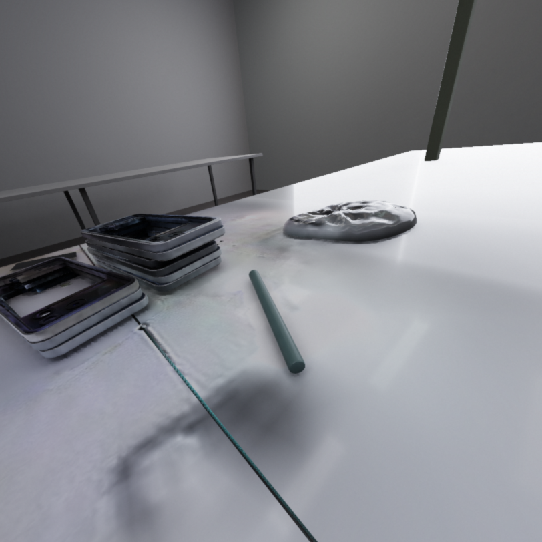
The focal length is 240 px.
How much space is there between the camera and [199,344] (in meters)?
0.16

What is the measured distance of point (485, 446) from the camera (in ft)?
0.32

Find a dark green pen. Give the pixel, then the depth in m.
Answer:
(290,354), 0.133 m

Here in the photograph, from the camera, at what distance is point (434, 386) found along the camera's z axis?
0.12 metres

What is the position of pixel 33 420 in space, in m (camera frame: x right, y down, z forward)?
(-0.127, 0.080, 0.114)

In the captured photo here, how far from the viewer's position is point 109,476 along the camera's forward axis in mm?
90

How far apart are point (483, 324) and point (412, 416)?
9.1cm

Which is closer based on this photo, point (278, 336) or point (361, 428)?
point (361, 428)

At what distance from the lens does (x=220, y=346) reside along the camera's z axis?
15.6 centimetres

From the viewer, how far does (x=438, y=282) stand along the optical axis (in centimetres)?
20.6

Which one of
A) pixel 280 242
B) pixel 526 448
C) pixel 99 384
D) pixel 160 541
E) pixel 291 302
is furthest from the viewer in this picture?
pixel 280 242

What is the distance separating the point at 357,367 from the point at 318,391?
28mm

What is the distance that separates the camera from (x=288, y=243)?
31.3cm

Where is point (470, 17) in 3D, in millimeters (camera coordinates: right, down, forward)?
(490, -620, 709)

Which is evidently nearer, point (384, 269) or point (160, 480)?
point (160, 480)

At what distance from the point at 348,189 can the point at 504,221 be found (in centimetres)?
31.2

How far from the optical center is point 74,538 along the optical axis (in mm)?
73

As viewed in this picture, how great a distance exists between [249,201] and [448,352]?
19.61 inches
